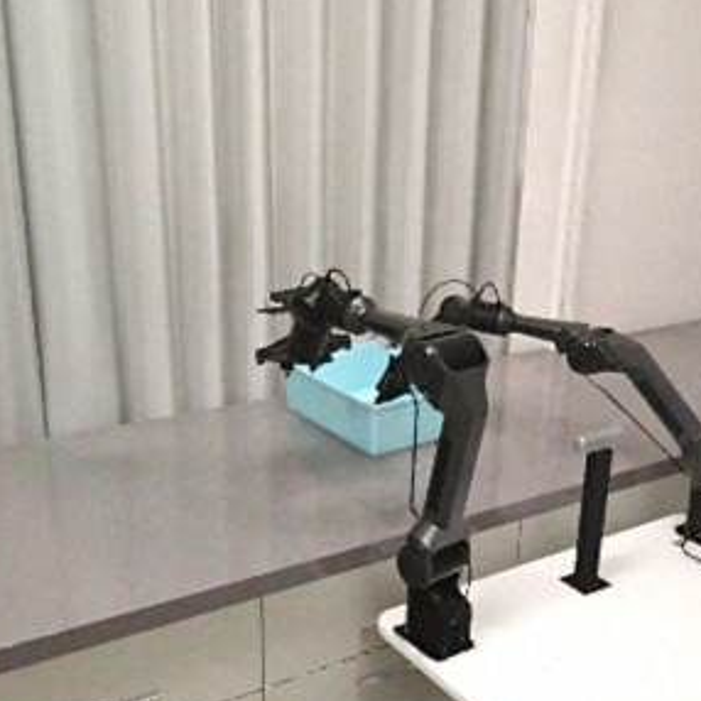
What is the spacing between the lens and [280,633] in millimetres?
1440

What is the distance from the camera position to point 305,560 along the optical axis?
4.644 feet

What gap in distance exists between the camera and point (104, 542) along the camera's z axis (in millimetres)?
1456

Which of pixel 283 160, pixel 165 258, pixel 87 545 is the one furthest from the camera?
pixel 283 160

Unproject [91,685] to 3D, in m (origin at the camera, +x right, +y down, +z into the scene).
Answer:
(-0.338, 0.437, 1.296)

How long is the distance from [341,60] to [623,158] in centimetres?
76.6

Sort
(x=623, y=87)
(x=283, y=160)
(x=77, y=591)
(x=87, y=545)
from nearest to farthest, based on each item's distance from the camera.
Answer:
(x=77, y=591) < (x=87, y=545) < (x=283, y=160) < (x=623, y=87)

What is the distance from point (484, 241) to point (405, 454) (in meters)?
0.699

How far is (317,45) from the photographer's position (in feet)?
6.226

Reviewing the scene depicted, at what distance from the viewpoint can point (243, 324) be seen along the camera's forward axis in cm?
200.8

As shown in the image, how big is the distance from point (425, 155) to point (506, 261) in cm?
33.7

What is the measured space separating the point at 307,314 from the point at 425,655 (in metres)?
0.506

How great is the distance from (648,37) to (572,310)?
2.067 ft

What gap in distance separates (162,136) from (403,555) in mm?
942

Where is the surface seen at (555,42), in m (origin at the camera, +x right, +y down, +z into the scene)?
(0.434, -0.650, 2.183)

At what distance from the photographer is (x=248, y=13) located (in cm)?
182.7

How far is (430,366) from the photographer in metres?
1.262

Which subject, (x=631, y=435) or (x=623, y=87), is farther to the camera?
(x=623, y=87)

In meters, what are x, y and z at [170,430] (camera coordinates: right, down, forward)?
(-0.335, 0.149, 1.877)

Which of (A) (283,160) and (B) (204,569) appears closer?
(B) (204,569)

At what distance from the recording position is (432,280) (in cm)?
225.7

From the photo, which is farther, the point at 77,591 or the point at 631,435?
the point at 631,435

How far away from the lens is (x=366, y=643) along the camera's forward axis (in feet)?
5.035
